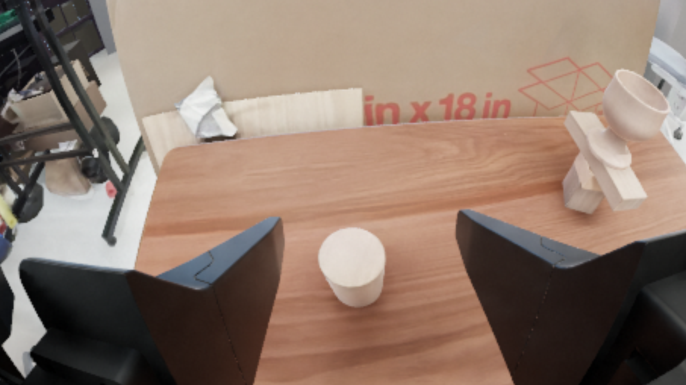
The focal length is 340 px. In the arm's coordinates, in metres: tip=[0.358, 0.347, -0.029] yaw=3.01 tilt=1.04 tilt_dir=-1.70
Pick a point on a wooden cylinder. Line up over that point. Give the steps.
Wooden cylinder: at (346, 255)
Spot straight below the gripper: (366, 280)
Offset right in the image ≈ -0.009 m
Offset up in the image ≈ 0.014 m
Image right, in the arm's axes = (cos(yaw), sin(yaw)) = (cos(3.01), sin(3.01)) = (-0.991, 0.131)
Image up, in the arm's axes = (-sin(yaw), cos(yaw)) = (-0.131, -0.991)
Move = offset right · image right + offset up · image up = -0.009 · (-0.991, 0.131) + 0.014 · (-0.131, -0.991) = (0.007, -0.015) m
Goal = tip + move = (0.358, 0.347) + (0.007, -0.015) = (0.365, 0.332) m
Distance to move = √(0.007² + (-0.015)²) = 0.017 m
Lined up before moving (within 0.02 m)? 0.017 < 0.02, so yes
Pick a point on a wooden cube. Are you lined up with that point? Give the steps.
Wooden cube: at (588, 203)
Spot straight below the gripper: (366, 280)
Offset right in the image ≈ 0.189 m
Offset up in the image ≈ 0.065 m
Image right, in the arm's axes = (cos(yaw), sin(yaw)) = (cos(3.01), sin(3.01)) = (-0.991, 0.131)
Image up, in the arm's axes = (-sin(yaw), cos(yaw)) = (-0.131, -0.991)
Move = offset right · image right + offset up · image up = 0.189 · (-0.991, 0.131) + 0.065 · (-0.131, -0.991) = (-0.196, -0.040) m
Goal = tip + move = (0.358, 0.347) + (-0.196, -0.040) = (0.162, 0.307) m
Distance to move = √((-0.196)² + (-0.040)²) = 0.200 m
Lined up (within 0.02 m)? 0.200 ≥ 0.02, so no
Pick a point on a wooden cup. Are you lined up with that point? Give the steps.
Wooden cup: at (623, 112)
Spot straight below the gripper: (366, 280)
Offset right in the image ≈ 0.166 m
Offset up in the image ≈ 0.069 m
Image right, in the arm's axes = (cos(yaw), sin(yaw)) = (cos(3.01), sin(3.01)) = (-0.991, 0.131)
Image up, in the arm's axes = (-sin(yaw), cos(yaw)) = (-0.131, -0.991)
Move = offset right · image right + offset up · image up = 0.166 · (-0.991, 0.131) + 0.069 · (-0.131, -0.991) = (-0.174, -0.047) m
Goal = tip + move = (0.358, 0.347) + (-0.174, -0.047) = (0.184, 0.300) m
Distance to move = √((-0.174)² + (-0.047)²) = 0.180 m
Lined up (within 0.02 m)? 0.180 ≥ 0.02, so no
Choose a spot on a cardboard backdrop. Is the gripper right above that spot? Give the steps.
Cardboard backdrop: at (508, 44)
Spot straight below the gripper: (366, 280)
Offset right in the image ≈ 0.154 m
Offset up in the image ≈ 0.218 m
Image right, in the arm's axes = (cos(yaw), sin(yaw)) = (cos(3.01), sin(3.01)) = (-0.991, 0.131)
Image up, in the arm's axes = (-sin(yaw), cos(yaw)) = (-0.131, -0.991)
Move = offset right · image right + offset up · image up = 0.154 · (-0.991, 0.131) + 0.218 · (-0.131, -0.991) = (-0.181, -0.196) m
Goal = tip + move = (0.358, 0.347) + (-0.181, -0.196) = (0.177, 0.151) m
Distance to move = √((-0.181)² + (-0.196)²) = 0.267 m
Lined up (within 0.02 m)? 0.267 ≥ 0.02, so no
